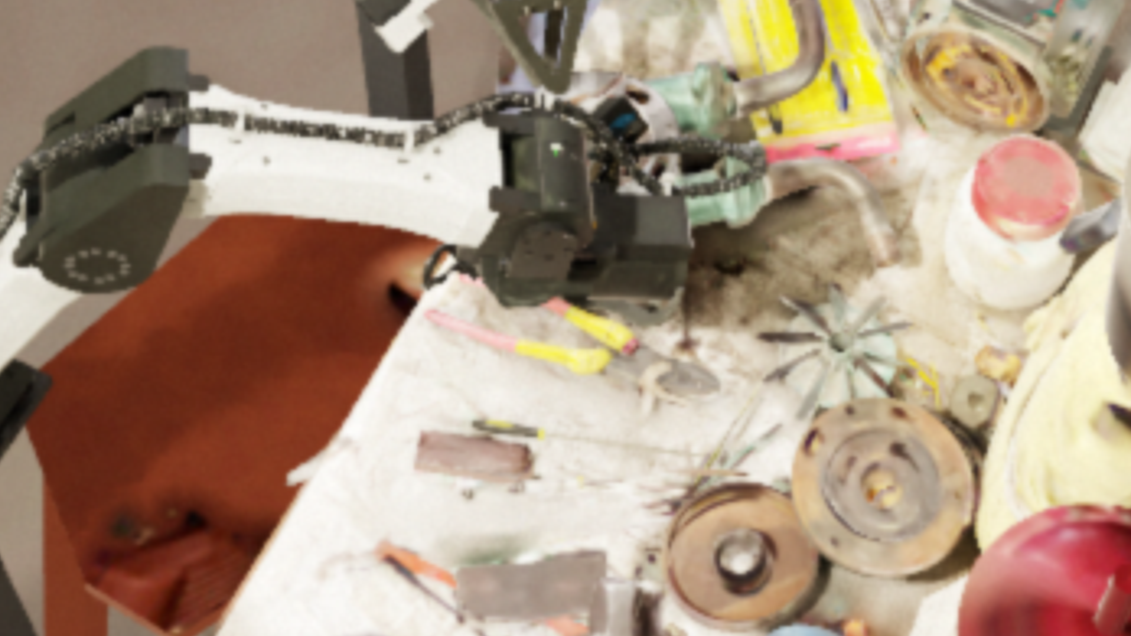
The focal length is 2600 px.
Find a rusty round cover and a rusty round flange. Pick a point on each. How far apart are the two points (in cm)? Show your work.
Rusty round cover: pixel (695, 562), depth ~ 174.0 cm
Rusty round flange: pixel (845, 468), depth ~ 173.1 cm
Offset in the image plane ~ 11.9 cm
Depth offset = 174.0 - 173.1 = 0.9 cm
Distance = sqrt(offset in the image plane**2 + depth offset**2) = sqrt(11.9**2 + 0.9**2) = 11.9 cm
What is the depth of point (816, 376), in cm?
181.4
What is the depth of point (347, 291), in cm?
217.6
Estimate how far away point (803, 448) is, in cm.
172.7
